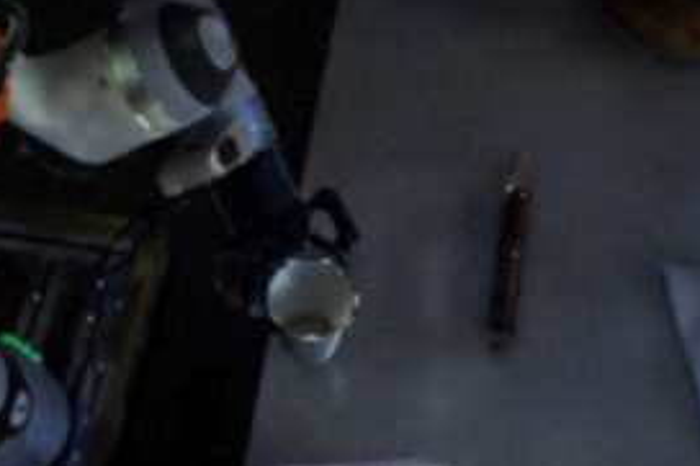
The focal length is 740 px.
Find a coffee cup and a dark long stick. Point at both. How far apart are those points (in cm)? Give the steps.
Coffee cup: pixel (307, 284), depth ≈ 77.9 cm
Dark long stick: pixel (508, 245), depth ≈ 87.5 cm
Difference in the image plane ≈ 24.5 cm
Depth difference = 87.5 - 77.9 = 9.6 cm
Distance = √(difference in the image plane² + depth difference²) = √(24.5² + 9.6²) = 26.3 cm
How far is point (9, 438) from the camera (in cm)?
72.7
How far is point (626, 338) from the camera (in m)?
0.834
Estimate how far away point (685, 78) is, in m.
0.980
